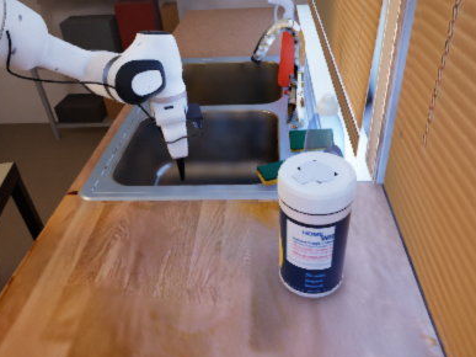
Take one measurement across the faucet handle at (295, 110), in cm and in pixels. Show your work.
Real size ~ 10.7 cm
Edges: (295, 87), (295, 129)
Size in pixels = 129 - 87 = 42 px
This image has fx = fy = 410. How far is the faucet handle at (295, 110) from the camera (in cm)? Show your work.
Distance from the camera = focal length * real size / size in pixels = 410 * 10.7 / 42 = 104.5 cm
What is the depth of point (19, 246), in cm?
202.3
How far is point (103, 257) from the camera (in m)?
0.722
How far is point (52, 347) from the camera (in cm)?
58.3
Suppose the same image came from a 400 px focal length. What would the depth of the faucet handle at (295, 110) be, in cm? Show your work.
Distance from the camera = focal length * real size / size in pixels = 400 * 10.7 / 42 = 101.9 cm
